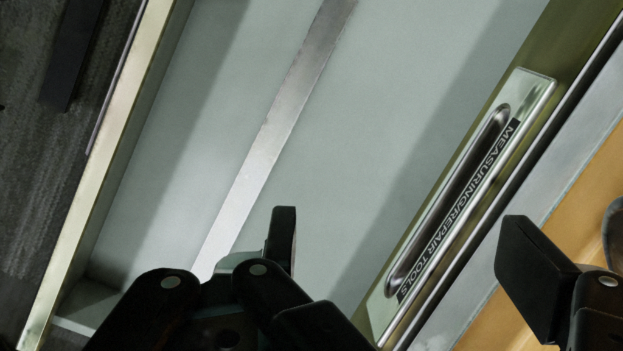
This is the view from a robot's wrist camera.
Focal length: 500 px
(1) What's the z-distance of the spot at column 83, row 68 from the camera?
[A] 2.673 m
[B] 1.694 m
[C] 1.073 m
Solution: C
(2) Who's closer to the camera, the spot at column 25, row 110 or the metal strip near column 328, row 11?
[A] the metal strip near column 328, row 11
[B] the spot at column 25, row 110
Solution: A
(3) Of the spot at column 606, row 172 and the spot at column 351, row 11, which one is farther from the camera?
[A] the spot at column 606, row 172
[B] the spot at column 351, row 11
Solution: B
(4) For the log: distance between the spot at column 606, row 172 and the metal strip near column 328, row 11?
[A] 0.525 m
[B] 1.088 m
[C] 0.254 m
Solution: C
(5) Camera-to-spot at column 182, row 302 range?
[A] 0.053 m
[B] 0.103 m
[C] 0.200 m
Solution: B
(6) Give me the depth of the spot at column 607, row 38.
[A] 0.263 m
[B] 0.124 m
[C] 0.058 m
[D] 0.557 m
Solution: A
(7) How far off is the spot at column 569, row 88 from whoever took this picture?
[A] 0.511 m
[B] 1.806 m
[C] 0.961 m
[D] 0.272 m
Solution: D
